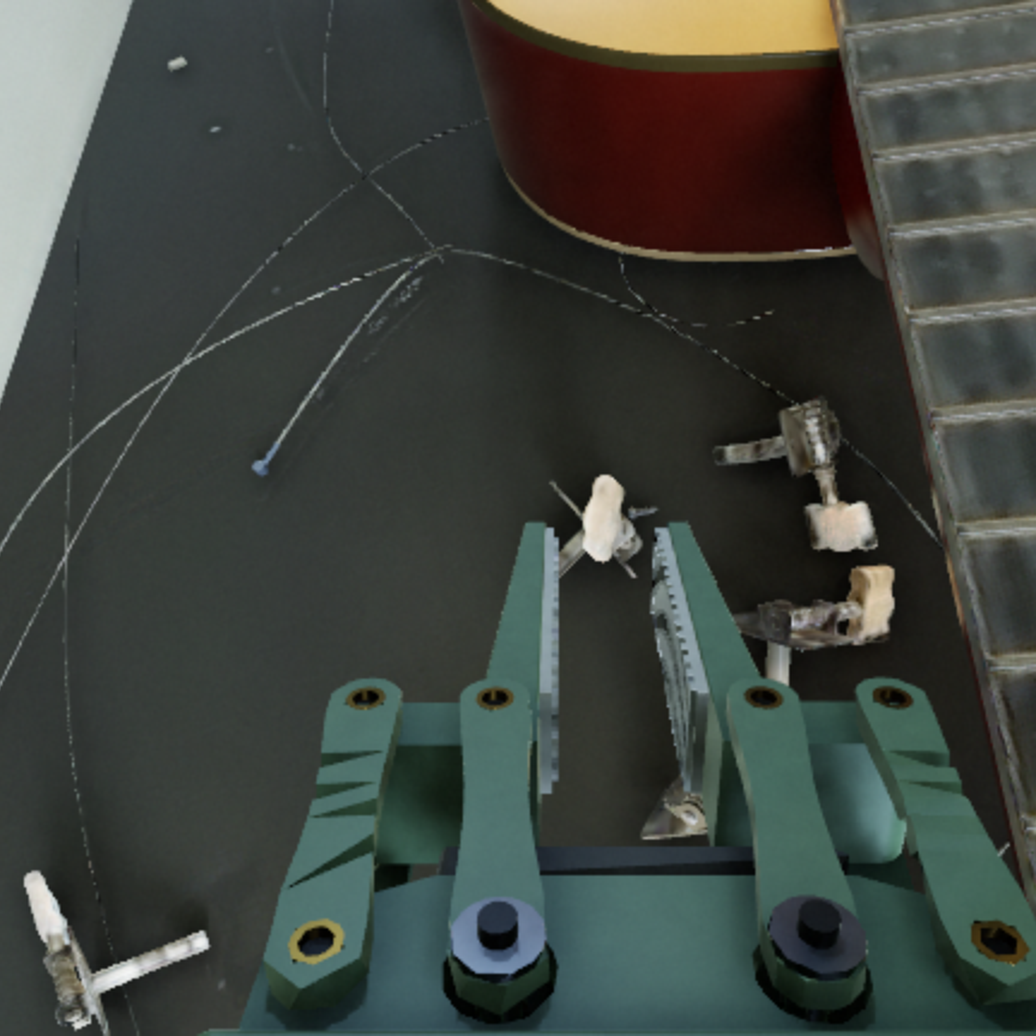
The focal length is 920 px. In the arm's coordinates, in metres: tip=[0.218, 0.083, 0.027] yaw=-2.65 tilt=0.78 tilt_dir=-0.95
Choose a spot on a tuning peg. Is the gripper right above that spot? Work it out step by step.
Tuning peg: pixel (598, 538)
Where the gripper would land: (623, 635)
Offset right in the image ≈ -0.003 m
Offset up in the image ≈ 0.018 m
Image right, in the arm's axes = (cos(yaw), sin(yaw)) = (cos(-2.65), sin(-2.65)) = (-0.882, -0.472)
Image up, in the arm's axes = (-sin(yaw), cos(yaw)) = (0.472, -0.882)
Move = offset right × image right + offset up × image up = -0.003 × (-0.882, -0.472) + 0.018 × (0.472, -0.882) = (0.011, -0.014) m
New position = tip + move = (0.218, 0.083) + (0.011, -0.014) = (0.229, 0.069) m
Length of the move = √(0.011² + (-0.014)²) = 0.018 m
Lined up (within 0.02 m)? 0.018 < 0.02, so yes
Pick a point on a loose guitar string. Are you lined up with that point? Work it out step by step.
Loose guitar string: pixel (260, 468)
Where the gripper would land: (623, 635)
Offset right in the image ≈ -0.118 m
Offset up in the image ≈ 0.059 m
Image right, in the arm's axes = (cos(yaw), sin(yaw)) = (cos(-2.65), sin(-2.65)) = (-0.882, -0.472)
Image up, in the arm's axes = (-sin(yaw), cos(yaw)) = (0.472, -0.882)
Move = offset right × image right + offset up × image up = -0.118 × (-0.882, -0.472) + 0.059 × (0.472, -0.882) = (0.132, 0.004) m
New position = tip + move = (0.218, 0.083) + (0.132, 0.004) = (0.350, 0.087) m
Length of the move = √(0.132² + 0.004²) = 0.132 m
Lined up (within 0.02 m)? 0.132 ≥ 0.02, so no
